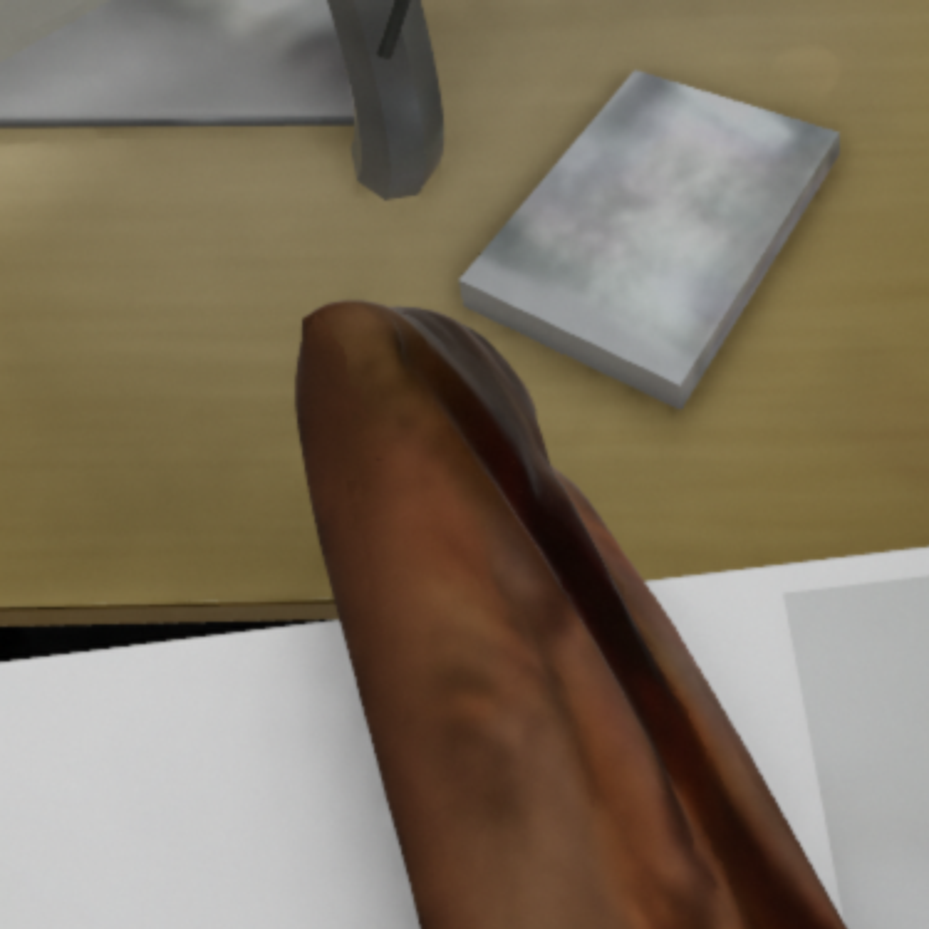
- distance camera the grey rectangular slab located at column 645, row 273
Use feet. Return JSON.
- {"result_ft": 5.1}
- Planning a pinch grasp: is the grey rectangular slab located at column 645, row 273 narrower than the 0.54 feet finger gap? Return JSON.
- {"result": true}
